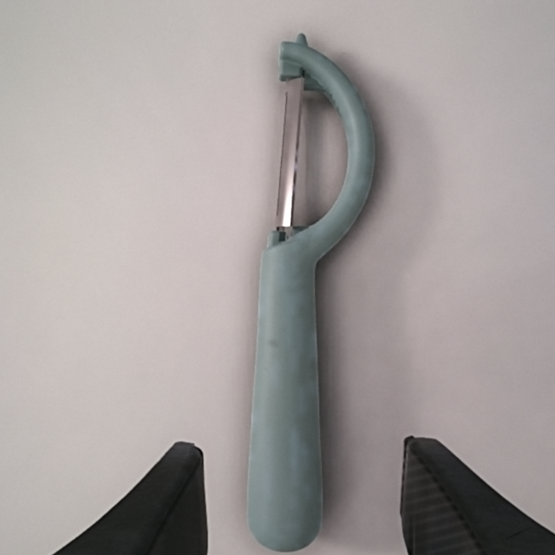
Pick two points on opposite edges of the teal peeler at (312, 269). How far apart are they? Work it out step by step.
Physical size ~ 15.4 cm
Edges: (288, 552), (330, 60)
Size in the image = sqrt((330 - 288)**2 + (552 - 60)**2) = 494 px
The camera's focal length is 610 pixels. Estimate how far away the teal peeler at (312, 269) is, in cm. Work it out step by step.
Depth = focal length * physical size / size in the image = 610 * 15.4 / 494 = 19.0 cm
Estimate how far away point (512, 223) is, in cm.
20.5
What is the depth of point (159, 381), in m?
0.211
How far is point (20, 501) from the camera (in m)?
0.213
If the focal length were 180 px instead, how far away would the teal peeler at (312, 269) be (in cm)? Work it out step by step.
Depth = focal length * physical size / size in the image = 180 * 15.4 / 494 = 5.6 cm
